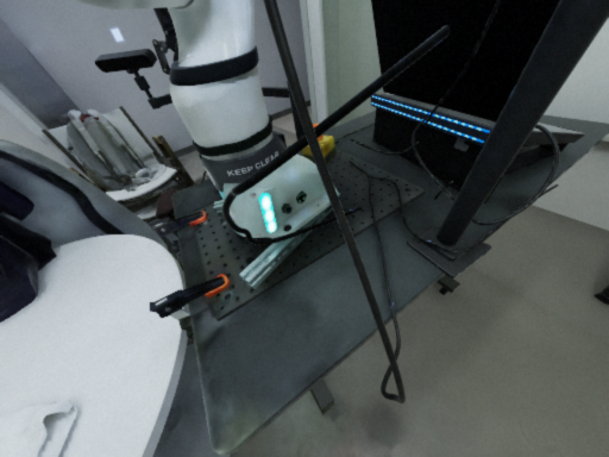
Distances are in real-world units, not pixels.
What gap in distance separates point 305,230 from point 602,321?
1.57 metres

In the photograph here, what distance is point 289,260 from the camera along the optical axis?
339mm

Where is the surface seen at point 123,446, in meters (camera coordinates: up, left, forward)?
(-0.327, 0.272, 0.291)

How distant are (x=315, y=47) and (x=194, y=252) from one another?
2165 millimetres

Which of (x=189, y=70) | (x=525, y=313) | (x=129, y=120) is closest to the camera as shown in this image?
(x=189, y=70)

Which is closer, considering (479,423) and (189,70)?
(189,70)

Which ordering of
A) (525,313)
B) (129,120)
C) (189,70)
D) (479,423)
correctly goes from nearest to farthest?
(189,70), (479,423), (525,313), (129,120)

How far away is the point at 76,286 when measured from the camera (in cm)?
52.7

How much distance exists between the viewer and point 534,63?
0.15m

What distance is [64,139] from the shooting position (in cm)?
121.0

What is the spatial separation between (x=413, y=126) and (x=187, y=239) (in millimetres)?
582

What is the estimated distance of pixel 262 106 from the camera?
0.25m

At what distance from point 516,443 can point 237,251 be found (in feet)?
3.90

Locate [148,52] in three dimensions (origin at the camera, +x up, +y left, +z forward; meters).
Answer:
(0.476, 0.424, 0.527)

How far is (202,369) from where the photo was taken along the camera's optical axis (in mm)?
250

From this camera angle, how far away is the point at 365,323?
0.26 metres

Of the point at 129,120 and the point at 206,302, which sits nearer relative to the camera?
the point at 206,302

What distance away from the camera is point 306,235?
0.37 meters

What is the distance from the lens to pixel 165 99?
2.097 feet

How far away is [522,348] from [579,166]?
1.15 m

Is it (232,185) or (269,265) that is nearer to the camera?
(232,185)

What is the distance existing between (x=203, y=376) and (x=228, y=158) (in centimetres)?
28.0

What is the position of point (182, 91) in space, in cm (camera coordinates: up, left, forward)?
(14.8, 13.1, 21.0)
